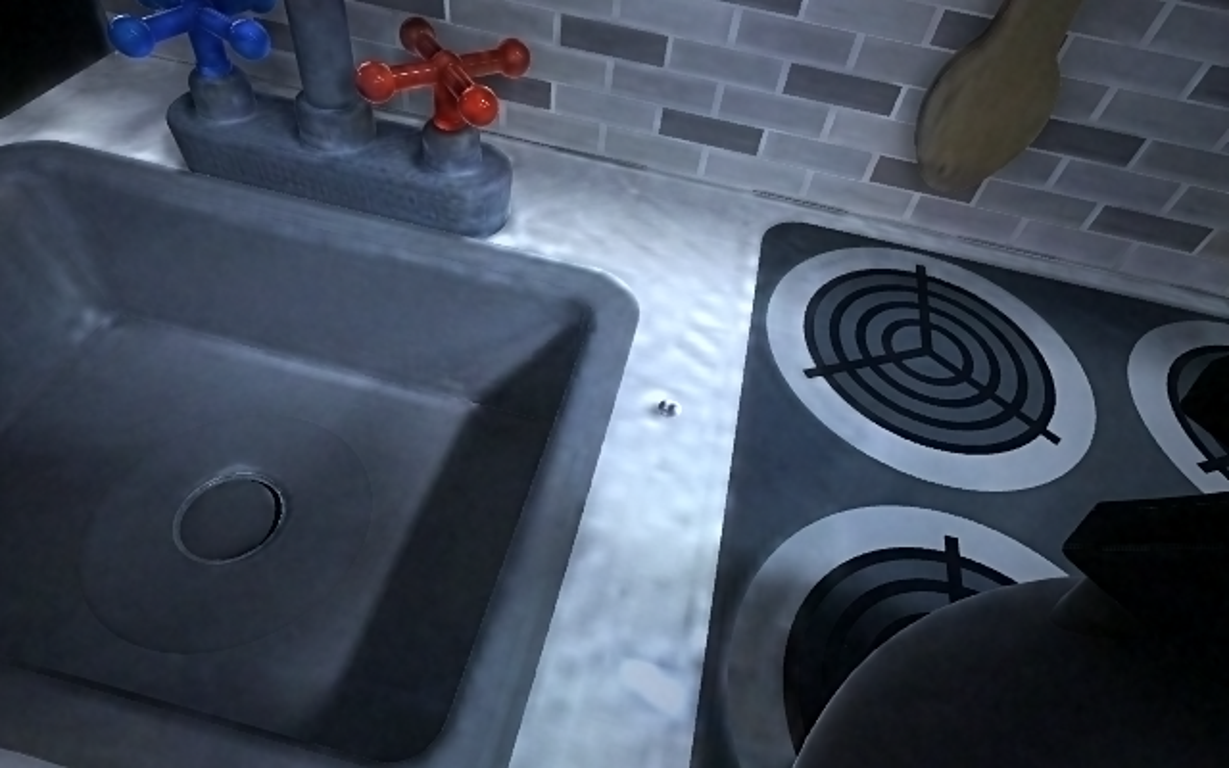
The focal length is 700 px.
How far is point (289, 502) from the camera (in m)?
0.260
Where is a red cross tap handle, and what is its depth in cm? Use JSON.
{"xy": [452, 70], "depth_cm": 22.7}
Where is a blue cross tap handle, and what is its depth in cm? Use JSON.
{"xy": [141, 35], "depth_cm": 22.1}
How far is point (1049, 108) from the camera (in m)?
0.249
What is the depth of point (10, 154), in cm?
26.2
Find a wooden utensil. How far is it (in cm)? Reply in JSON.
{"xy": [1024, 83], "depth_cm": 24.4}
